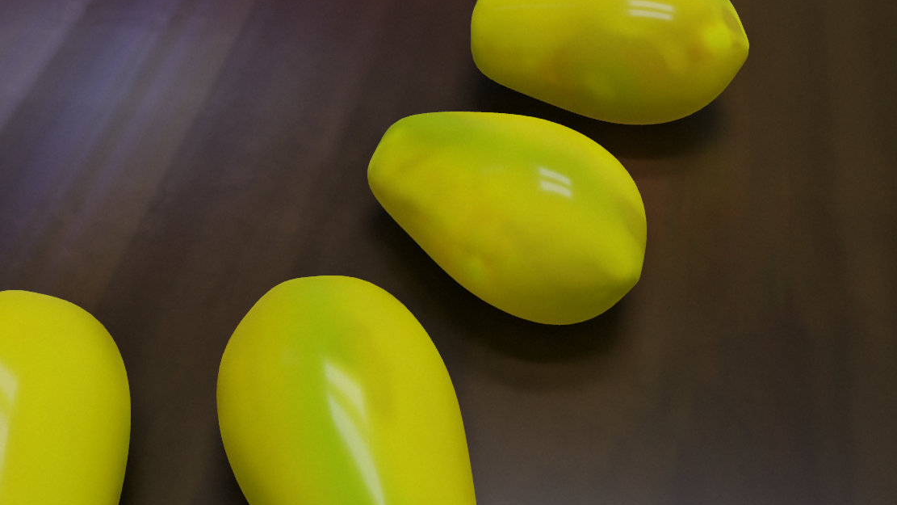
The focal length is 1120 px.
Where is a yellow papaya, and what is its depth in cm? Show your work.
Pixel: (550, 34)
Edge pixels: (470, 41), (748, 41)
Size in the image = 748 - 470 = 278 px
True size ≈ 11.0 cm
Distance = focal length * true size / size in the image = 1120 * 11.0 / 278 = 44.3 cm
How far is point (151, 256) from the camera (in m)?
0.41
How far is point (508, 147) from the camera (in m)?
0.37
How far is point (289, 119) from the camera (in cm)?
46.8
